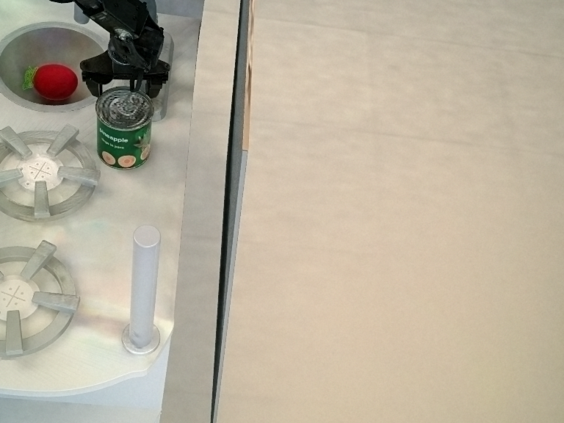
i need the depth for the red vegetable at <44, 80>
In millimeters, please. By my estimate, the red vegetable at <44, 80> is 1134 millimetres from the camera.
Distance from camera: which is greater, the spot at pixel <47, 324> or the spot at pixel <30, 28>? Checking the spot at pixel <47, 324> against the spot at pixel <30, 28>, the farther from the camera turns out to be the spot at pixel <30, 28>.
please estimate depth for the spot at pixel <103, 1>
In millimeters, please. In camera coordinates, the spot at pixel <103, 1> has a depth of 837 millimetres.
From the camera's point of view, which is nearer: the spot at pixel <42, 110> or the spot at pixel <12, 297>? Of the spot at pixel <42, 110> and the spot at pixel <12, 297>, the one in front from the camera's view is the spot at pixel <12, 297>.
